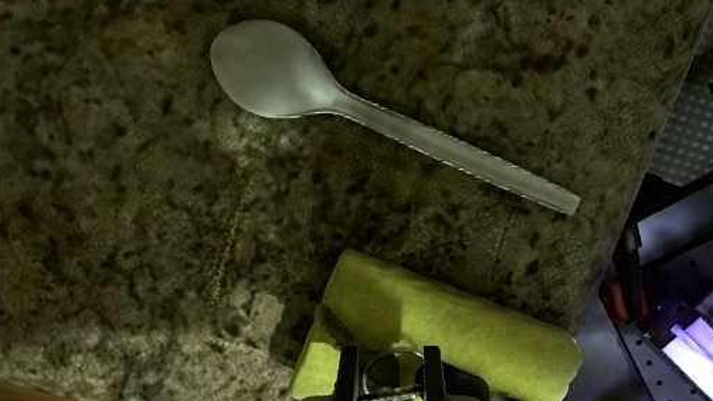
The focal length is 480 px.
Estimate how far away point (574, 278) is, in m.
0.218
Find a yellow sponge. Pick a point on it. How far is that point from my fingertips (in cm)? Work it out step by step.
Where the fingertips would meet: pixel (391, 368), depth ≈ 18.3 cm
Yellow sponge: pixel (516, 369), depth ≈ 20.5 cm
Ahead = object depth − fingertip depth = 20.5 − 18.3 = 2.2 cm
Right of the fingertips ≈ 5.4 cm
Down from the fingertips ≈ 0.8 cm
Distance = √(ahead² + right² + down²) = √(2.2² + 5.4² + 0.8²) = 5.9 cm
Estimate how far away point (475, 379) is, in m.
0.202
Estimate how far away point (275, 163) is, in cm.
20.7
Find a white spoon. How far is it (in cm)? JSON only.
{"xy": [275, 71], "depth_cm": 18.5}
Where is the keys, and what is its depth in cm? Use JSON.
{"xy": [370, 383], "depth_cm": 20.0}
